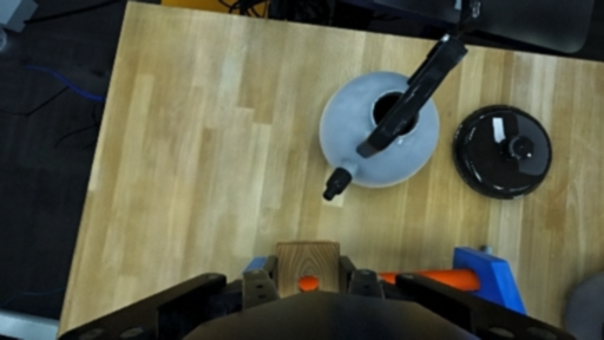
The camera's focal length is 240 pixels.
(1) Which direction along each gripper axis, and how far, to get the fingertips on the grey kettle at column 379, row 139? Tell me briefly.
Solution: Head 5.7 cm right, 9.3 cm up and 2.2 cm forward.
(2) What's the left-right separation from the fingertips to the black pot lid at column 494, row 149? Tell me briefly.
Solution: Estimate: 23.5 cm right.
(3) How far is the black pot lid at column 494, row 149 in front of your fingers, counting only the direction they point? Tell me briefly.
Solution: Around 13.2 cm forward.
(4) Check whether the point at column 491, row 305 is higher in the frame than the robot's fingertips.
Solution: No.
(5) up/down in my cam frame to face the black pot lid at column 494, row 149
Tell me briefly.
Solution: Nudge it up.
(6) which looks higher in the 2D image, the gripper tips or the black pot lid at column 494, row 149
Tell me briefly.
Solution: In the 2D image, the black pot lid at column 494, row 149 appears higher than the gripper tips.
